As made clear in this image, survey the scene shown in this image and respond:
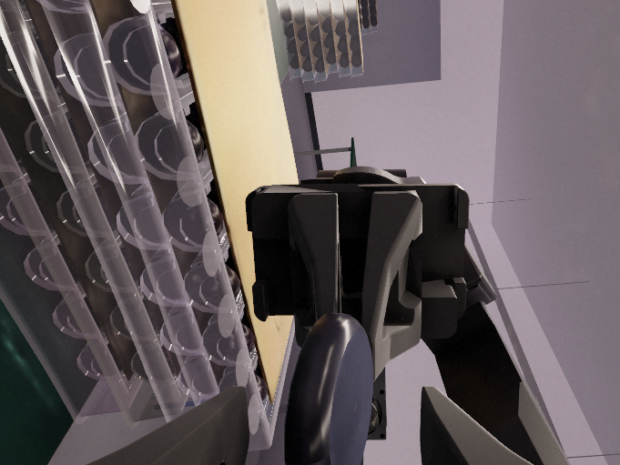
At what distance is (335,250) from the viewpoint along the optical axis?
15.3cm

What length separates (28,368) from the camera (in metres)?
0.404

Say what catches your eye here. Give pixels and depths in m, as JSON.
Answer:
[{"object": "cardboard sheet", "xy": [209, 29], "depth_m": 0.309}]

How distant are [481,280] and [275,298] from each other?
276 mm

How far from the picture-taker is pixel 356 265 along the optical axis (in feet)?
0.711

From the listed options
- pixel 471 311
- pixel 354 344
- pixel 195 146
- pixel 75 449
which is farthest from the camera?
pixel 75 449

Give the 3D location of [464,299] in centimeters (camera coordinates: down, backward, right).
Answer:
(3.2, -20.6, 7.4)

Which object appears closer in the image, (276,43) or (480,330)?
(480,330)

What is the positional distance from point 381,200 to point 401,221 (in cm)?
1.6

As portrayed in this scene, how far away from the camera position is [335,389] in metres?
0.090

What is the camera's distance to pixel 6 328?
38.6 centimetres

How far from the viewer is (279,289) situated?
0.740 ft

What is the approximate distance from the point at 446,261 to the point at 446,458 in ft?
0.501

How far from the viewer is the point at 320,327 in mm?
97

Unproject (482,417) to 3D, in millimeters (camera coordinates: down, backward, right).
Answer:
(197, -463, 184)

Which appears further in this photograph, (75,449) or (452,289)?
(75,449)

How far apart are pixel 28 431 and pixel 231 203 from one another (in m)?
0.255

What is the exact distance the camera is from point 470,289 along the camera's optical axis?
0.433 meters
